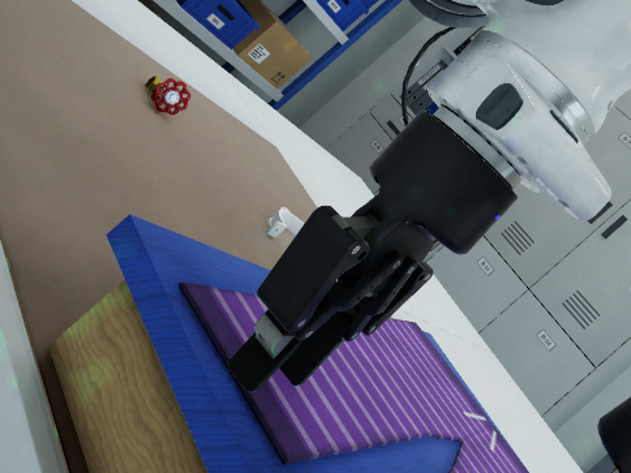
**Estimate the camera's range to pixel (337, 438). (in centimeters)**
42.2 cm

**Estimate the camera's range to pixel (316, 444). (in centimeters)**
39.6 cm

**Estimate the camera's range to pixel (429, 16). (in centimeters)**
42.6 cm

**Estimate the camera's range to pixel (462, 149). (in centimeters)**
31.4 cm

